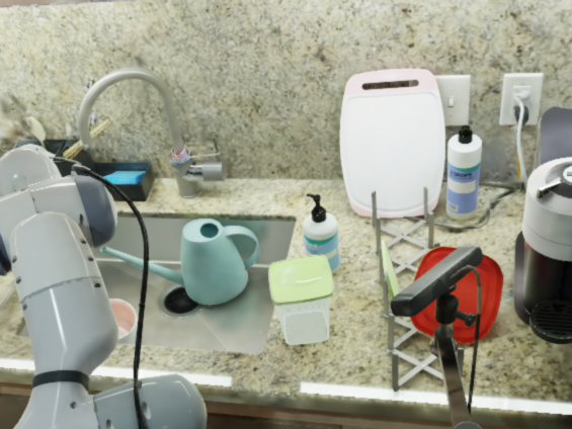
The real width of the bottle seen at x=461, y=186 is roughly 0.06m.
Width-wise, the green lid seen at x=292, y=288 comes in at 0.11m.
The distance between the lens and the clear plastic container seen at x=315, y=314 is 1.44m.
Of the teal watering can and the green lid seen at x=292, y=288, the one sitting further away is the teal watering can.
